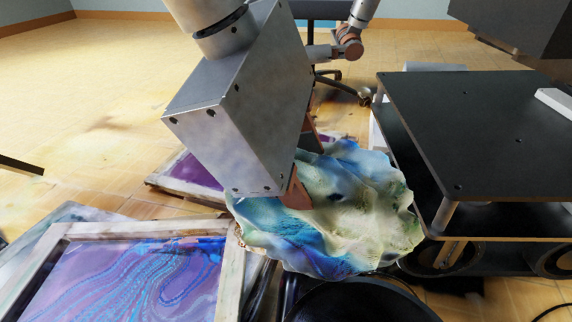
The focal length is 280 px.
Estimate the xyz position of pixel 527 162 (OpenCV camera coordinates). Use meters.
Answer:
(0.381, 0.003, 0.439)

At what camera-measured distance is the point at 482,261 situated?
70.1 cm

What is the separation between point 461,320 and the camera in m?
0.620

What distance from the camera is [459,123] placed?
536 millimetres

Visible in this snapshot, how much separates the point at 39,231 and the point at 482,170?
99.7 centimetres

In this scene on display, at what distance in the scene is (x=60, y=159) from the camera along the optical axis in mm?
1133

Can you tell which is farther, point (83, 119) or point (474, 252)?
point (83, 119)

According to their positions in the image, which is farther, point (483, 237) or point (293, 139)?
point (483, 237)

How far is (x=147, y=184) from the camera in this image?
95.8 centimetres

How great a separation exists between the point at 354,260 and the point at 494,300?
1.917ft

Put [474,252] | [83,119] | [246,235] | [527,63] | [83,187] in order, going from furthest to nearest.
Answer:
[83,119]
[83,187]
[474,252]
[527,63]
[246,235]

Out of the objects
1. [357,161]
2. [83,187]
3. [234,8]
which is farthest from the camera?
[83,187]

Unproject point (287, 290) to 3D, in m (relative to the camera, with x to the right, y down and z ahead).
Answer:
(0.004, 0.278, 0.599)

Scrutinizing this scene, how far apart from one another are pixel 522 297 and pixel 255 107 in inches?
32.74

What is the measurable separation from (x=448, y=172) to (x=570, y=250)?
43.5 cm

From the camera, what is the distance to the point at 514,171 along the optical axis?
0.424 metres

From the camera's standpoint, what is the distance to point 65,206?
30.90 inches

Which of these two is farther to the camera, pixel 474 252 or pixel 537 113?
pixel 474 252

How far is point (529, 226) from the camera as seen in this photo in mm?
453

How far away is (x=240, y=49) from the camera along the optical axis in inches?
6.90

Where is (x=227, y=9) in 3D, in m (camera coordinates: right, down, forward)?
(-0.033, -0.086, 0.158)

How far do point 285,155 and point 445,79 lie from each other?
0.674 metres

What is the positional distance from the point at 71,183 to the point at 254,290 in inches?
32.93
